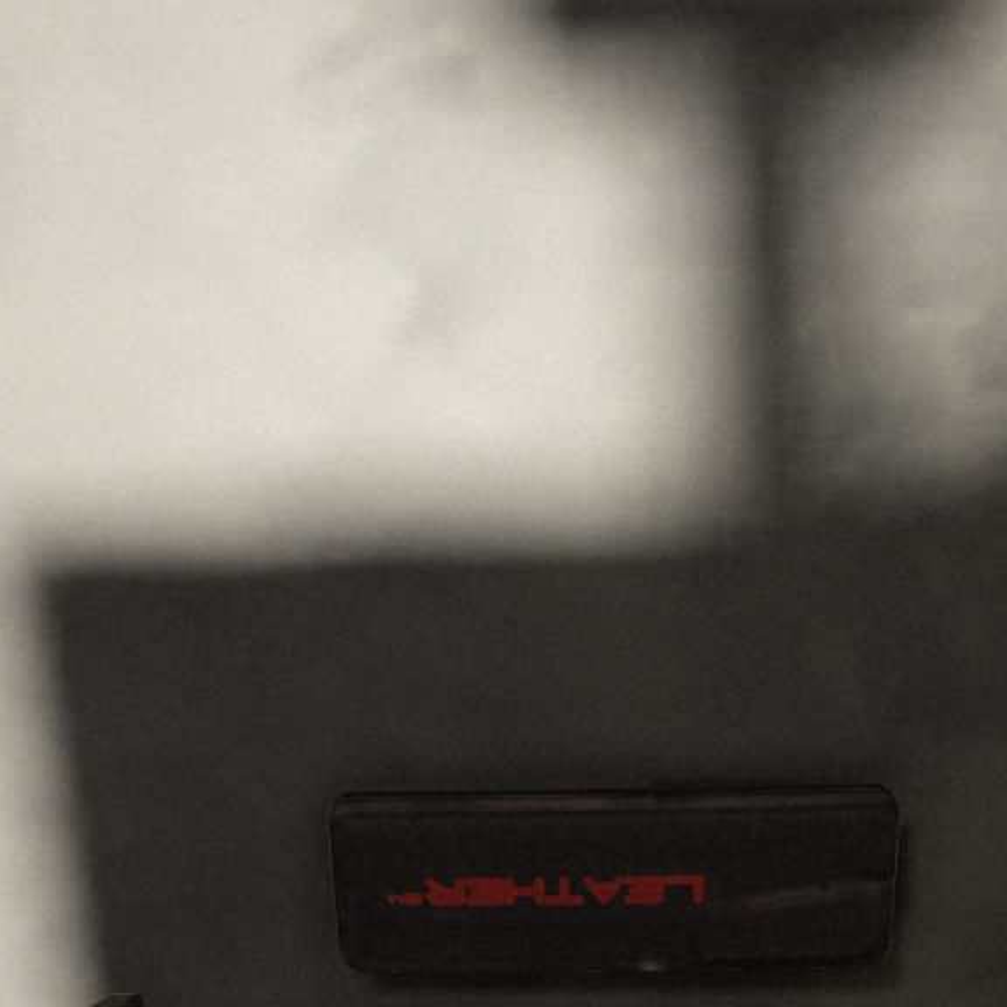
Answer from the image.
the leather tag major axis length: 7 cm
